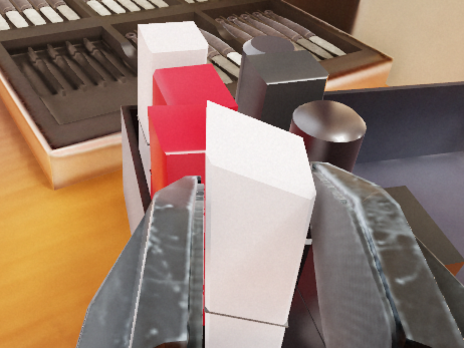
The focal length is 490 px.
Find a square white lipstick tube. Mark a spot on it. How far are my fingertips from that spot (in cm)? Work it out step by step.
Where the fingertips would meet: pixel (253, 180), depth ~ 10.6 cm
Square white lipstick tube: pixel (239, 239), depth ~ 9.6 cm
Forward = object depth - fingertip depth = 9.6 - 10.6 = -1.0 cm
Right of the fingertips ~ -0.4 cm
Down from the fingertips ~ 1.1 cm
Total distance = sqrt(forward**2 + right**2 + down**2) = sqrt((-1.0)**2 + (-0.4)**2 + 1.1**2) = 1.5 cm
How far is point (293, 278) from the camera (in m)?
0.10
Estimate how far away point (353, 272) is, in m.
0.07
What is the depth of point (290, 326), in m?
0.15
